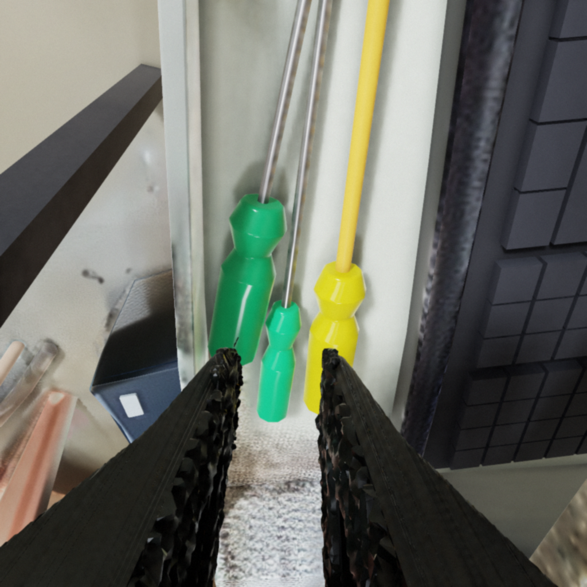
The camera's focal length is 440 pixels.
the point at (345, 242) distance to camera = 173 millimeters
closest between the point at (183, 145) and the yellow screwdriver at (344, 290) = the point at (183, 145)
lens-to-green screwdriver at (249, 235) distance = 158 millimeters
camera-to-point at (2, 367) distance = 988 millimeters
